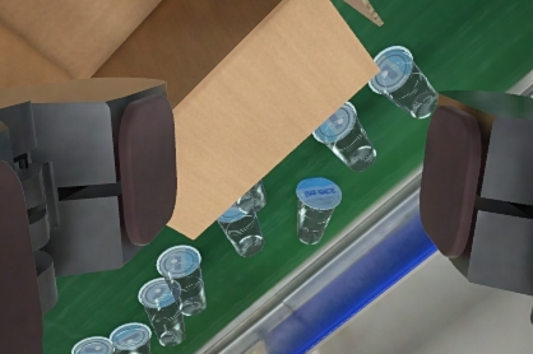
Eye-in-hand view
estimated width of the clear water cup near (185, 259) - 4.8cm
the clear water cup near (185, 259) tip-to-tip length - 9.9cm
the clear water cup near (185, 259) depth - 78.2cm
